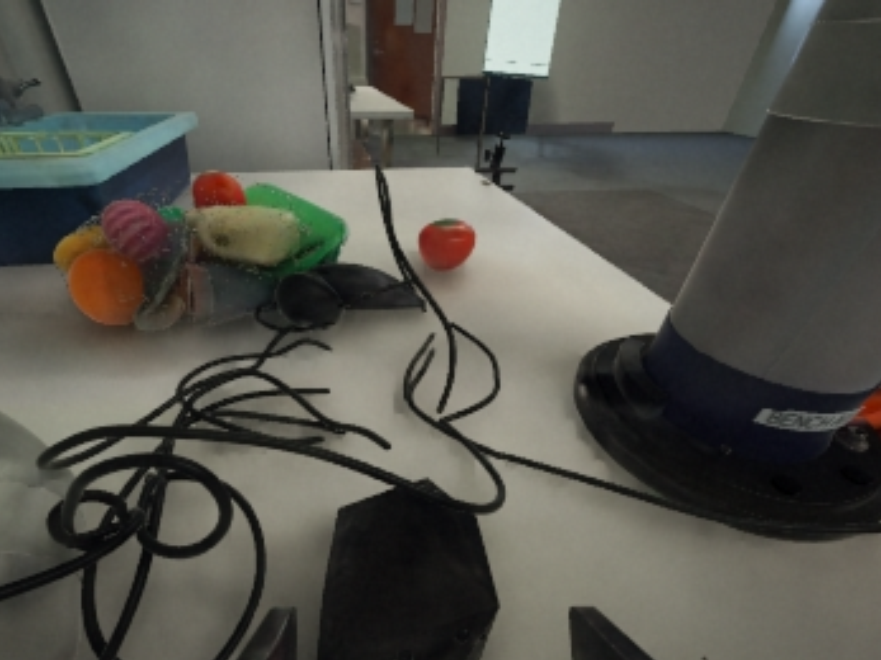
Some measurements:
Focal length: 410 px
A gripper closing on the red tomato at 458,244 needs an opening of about 2.2 inches.
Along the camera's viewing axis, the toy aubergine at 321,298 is 12.4 inches out.
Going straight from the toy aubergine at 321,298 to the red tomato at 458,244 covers 6.5 inches.
